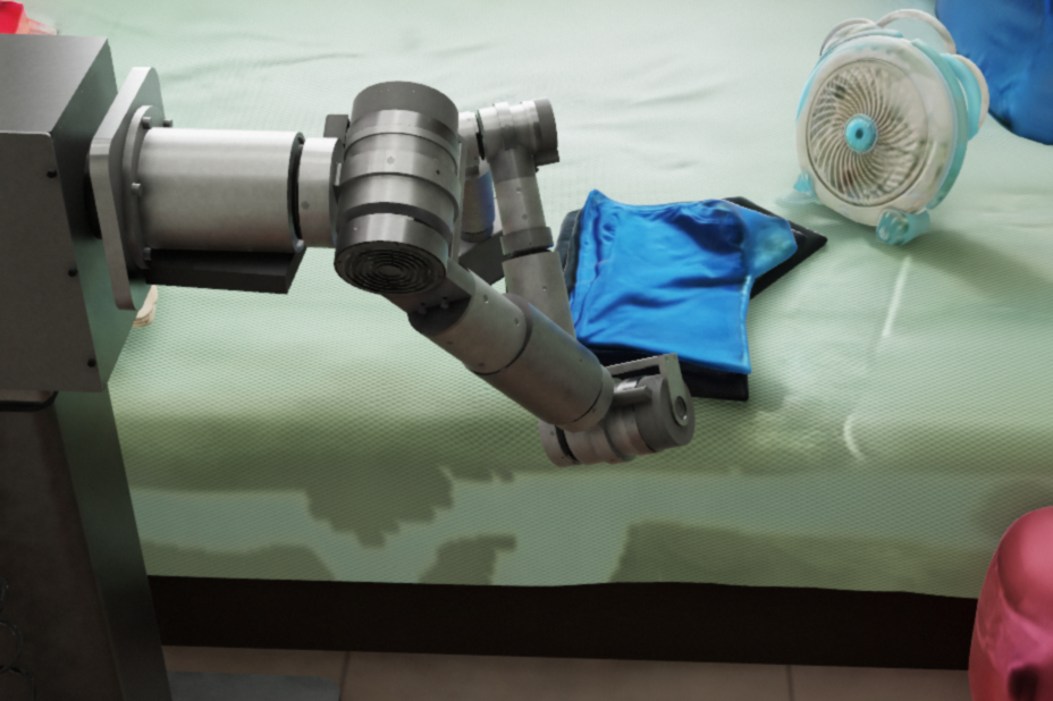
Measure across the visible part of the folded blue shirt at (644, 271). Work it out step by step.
Physical span ≈ 23.4 cm
Endpoints: (566, 259), (751, 289)
Span in the image = √((751 − 566)² + (289 − 259)²) = 187 px
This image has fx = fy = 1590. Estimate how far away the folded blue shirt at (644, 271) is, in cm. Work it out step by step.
Depth = focal length × physical span ÷ span in the image = 1590 × 23.4 ÷ 187 = 199.0 cm
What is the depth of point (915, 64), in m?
2.069
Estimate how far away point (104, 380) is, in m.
1.388
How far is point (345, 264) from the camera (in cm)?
131.8
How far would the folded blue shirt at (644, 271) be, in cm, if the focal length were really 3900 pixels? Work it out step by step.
Depth = focal length × physical span ÷ span in the image = 3900 × 23.4 ÷ 187 = 488.0 cm
